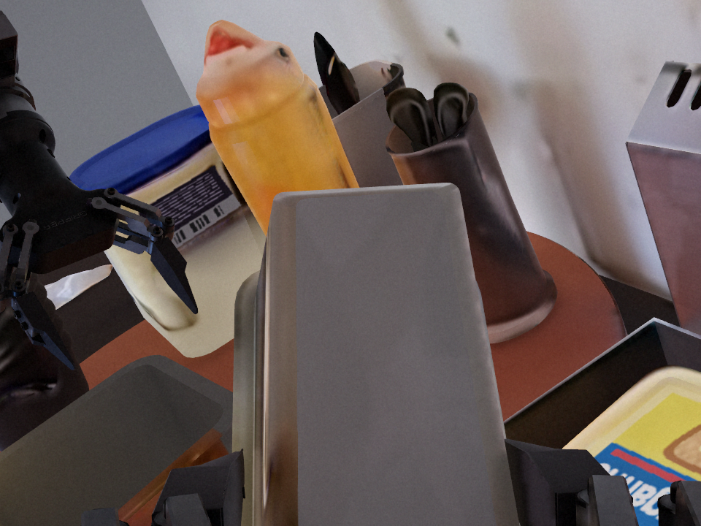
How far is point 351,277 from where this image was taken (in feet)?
0.748

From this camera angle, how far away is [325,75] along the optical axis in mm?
835

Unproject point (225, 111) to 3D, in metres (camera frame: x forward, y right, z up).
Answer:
(0.606, -0.078, 0.095)

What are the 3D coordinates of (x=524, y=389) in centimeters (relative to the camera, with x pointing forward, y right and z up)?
(67.1, 11.9, -8.7)

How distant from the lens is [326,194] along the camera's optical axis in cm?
24.3

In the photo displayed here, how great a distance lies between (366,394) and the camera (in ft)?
0.694

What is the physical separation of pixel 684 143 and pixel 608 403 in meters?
0.130

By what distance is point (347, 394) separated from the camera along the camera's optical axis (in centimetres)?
21.1

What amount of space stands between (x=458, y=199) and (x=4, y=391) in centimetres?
60.9

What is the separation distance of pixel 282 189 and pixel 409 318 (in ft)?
1.357

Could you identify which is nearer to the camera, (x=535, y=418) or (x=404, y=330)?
(x=404, y=330)

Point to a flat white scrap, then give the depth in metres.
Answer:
(70, 286), 1.287 metres

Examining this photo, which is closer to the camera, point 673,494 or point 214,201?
point 673,494

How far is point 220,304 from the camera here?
0.885 meters

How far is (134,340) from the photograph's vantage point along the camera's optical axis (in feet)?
3.278

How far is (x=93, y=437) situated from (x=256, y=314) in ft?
1.369

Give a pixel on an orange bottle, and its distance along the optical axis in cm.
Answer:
(272, 155), 61.3 cm

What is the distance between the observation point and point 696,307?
0.512 m

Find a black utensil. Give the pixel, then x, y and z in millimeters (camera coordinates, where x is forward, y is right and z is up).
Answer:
(331, 67), at (824, -16, 166)

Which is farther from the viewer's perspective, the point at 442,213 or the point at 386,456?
the point at 442,213
